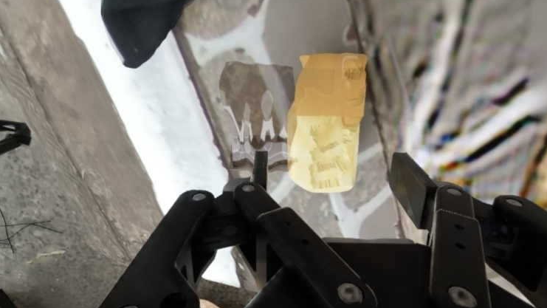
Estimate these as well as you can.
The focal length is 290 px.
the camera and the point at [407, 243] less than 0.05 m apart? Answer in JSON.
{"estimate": false}
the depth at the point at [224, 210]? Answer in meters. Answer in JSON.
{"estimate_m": 0.116}
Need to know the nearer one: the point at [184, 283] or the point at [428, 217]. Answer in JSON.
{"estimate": "point at [184, 283]"}
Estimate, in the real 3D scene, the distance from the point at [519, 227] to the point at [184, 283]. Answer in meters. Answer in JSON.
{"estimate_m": 0.111}
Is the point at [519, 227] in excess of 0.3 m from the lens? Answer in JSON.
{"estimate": false}
